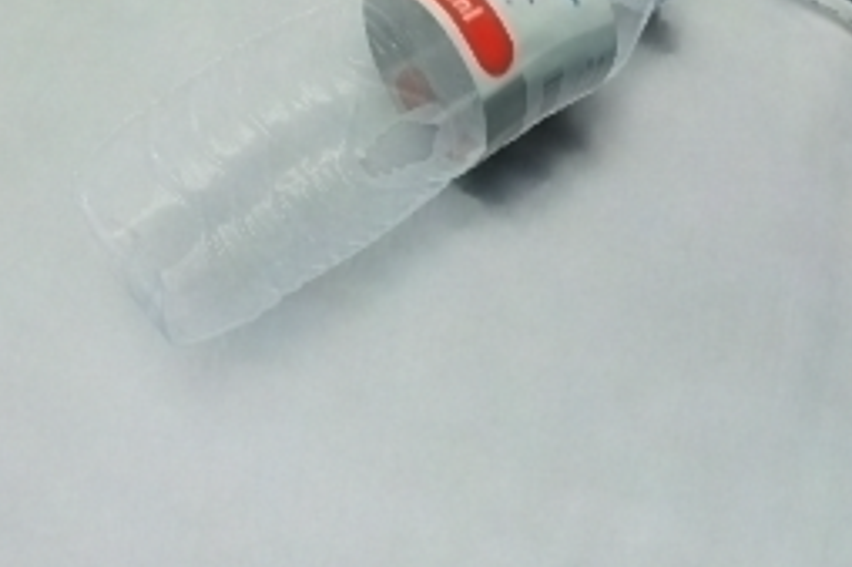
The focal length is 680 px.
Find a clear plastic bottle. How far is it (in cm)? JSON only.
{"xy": [256, 166], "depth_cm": 16.0}
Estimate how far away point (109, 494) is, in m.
0.200
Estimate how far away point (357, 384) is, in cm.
21.2
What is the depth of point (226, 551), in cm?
19.7
